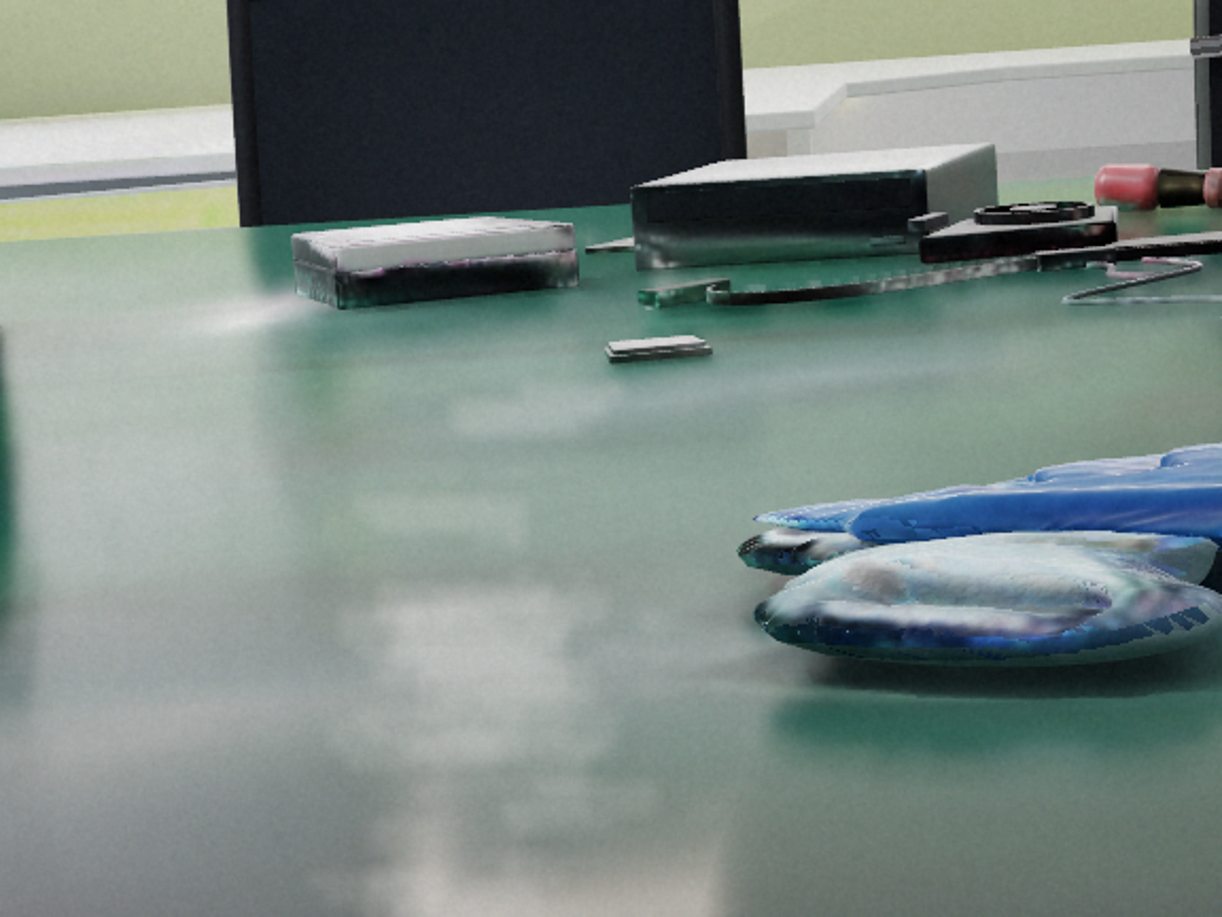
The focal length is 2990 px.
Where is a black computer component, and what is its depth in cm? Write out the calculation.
Pixel: (1019, 234)
Opposite edges: (921, 238), (1118, 221)
Apparent size = √((1118 − 921)² + (238 − 221)²) = 198 px
Actual size ≈ 9.9 cm
Depth = focal length × actual size ÷ apparent size = 2990 × 9.9 ÷ 198 = 149.5 cm
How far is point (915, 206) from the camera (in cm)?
149.7
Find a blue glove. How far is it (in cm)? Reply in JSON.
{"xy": [898, 561], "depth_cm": 62.6}
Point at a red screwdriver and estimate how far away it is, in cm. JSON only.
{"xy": [1116, 179], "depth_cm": 164.7}
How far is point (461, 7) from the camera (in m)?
2.447
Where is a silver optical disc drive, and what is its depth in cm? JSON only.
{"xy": [777, 219], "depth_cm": 150.7}
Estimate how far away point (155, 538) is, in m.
0.843
